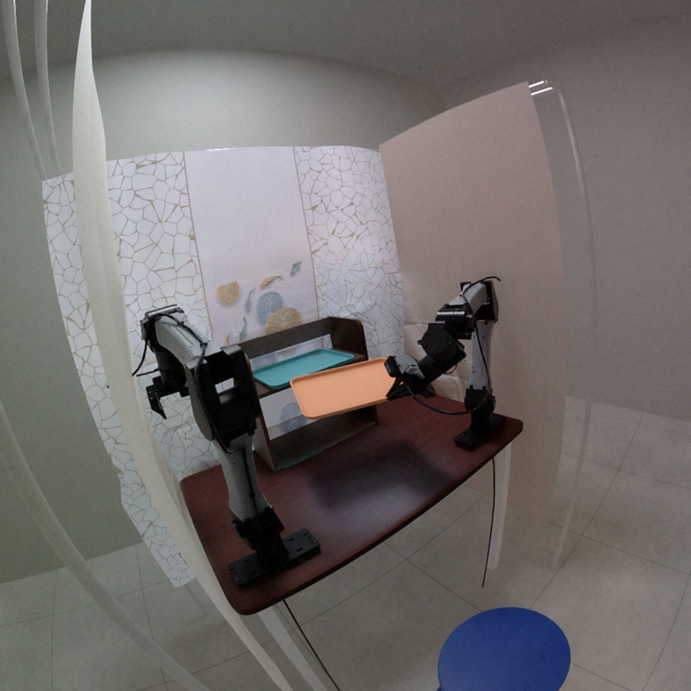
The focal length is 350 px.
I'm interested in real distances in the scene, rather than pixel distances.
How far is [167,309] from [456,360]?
1.976 feet

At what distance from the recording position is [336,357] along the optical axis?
114.3 cm

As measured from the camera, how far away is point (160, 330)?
1.850ft

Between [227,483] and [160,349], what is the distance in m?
0.29

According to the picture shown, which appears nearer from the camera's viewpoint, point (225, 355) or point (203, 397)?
point (203, 397)

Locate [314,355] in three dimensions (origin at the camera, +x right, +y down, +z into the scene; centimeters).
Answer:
(-11.0, 3.7, 121.3)

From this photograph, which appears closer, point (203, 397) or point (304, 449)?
point (203, 397)

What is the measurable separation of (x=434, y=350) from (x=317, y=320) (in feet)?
2.05

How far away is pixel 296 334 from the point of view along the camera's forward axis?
3.857 feet

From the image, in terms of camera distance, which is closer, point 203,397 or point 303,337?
point 203,397

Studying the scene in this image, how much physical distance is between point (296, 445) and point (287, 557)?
50.4 centimetres

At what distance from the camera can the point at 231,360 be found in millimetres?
490

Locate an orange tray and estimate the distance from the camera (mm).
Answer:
(340, 390), 877 mm

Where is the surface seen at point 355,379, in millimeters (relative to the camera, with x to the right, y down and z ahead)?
(28, 91, 923)

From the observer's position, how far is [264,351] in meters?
1.12

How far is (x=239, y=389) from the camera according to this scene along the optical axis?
498 mm

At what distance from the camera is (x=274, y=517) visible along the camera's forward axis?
0.63 meters

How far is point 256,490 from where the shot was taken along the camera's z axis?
0.57m
